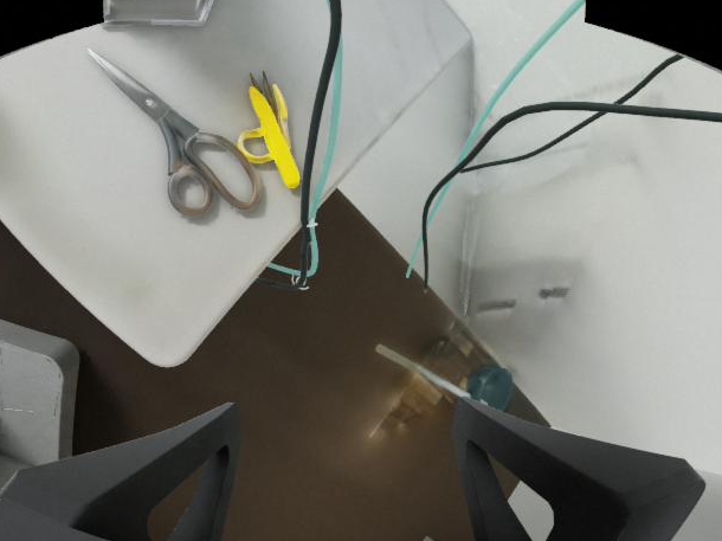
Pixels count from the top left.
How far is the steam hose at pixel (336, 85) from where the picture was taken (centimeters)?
28.2
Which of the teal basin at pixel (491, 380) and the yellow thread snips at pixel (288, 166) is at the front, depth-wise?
yellow thread snips
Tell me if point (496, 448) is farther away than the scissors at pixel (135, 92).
no
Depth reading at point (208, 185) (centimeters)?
32.0
